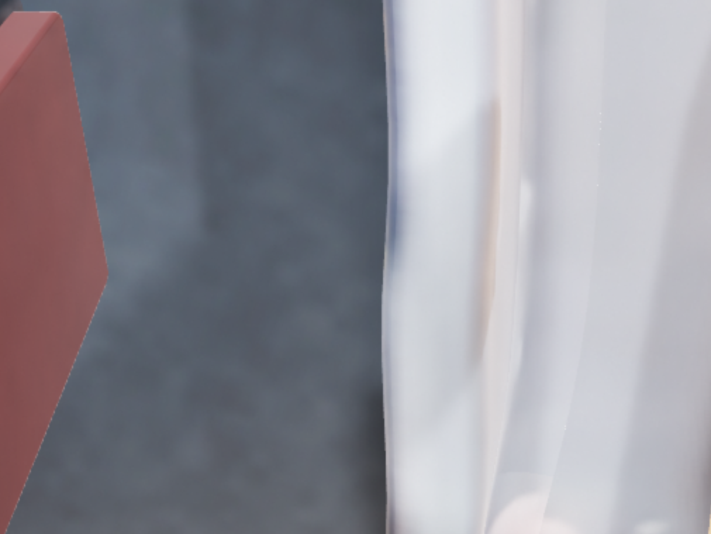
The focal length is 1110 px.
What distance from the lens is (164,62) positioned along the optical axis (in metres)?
0.156

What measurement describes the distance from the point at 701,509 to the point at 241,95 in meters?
0.095

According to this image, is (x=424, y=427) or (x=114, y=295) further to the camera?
(x=114, y=295)

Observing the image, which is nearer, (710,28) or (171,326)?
(710,28)

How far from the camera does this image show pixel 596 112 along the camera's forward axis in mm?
149

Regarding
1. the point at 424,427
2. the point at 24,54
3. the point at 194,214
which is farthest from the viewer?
the point at 194,214

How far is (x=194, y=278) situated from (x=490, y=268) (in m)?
0.064

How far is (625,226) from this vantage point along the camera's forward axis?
0.155 meters

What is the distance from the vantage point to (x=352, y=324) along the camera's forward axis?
168 mm

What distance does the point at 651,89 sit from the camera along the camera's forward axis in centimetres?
14.7

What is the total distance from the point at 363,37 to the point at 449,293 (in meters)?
0.052

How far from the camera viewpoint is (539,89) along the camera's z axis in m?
0.147

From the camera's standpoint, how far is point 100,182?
164mm

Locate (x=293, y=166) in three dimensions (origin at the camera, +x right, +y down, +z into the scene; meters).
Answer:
(-0.009, -0.014, 0.159)

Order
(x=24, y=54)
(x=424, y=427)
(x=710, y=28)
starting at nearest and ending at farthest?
(x=24, y=54), (x=424, y=427), (x=710, y=28)

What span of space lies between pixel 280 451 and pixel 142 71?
6.4cm

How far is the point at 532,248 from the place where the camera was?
0.155m

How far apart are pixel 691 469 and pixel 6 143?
0.133 metres

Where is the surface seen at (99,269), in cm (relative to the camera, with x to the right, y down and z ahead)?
(-1.9, 0.0, 8.2)

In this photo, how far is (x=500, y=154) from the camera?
114mm

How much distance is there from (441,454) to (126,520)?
0.284 feet

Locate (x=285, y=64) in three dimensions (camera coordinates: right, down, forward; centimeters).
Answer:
(-1.0, -2.8, 15.4)

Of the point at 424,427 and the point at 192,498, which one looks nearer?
the point at 424,427
